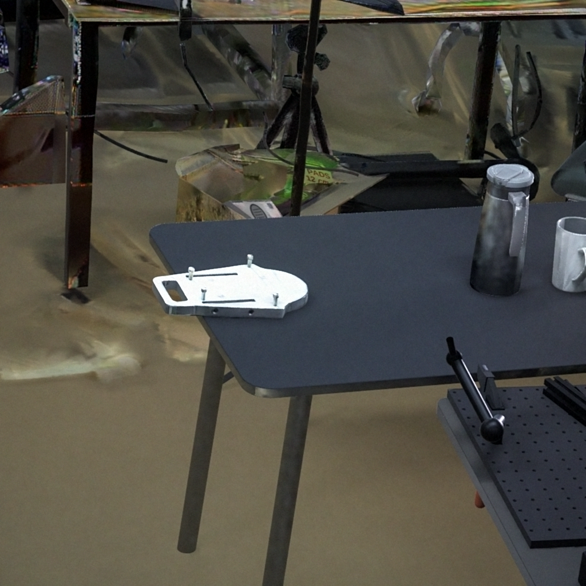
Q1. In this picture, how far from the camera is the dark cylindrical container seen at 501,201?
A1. 4.26 metres

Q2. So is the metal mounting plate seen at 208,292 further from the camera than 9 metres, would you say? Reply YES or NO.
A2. NO

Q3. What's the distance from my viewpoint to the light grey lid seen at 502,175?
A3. 4.25 metres

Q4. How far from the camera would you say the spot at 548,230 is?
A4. 4.64 metres

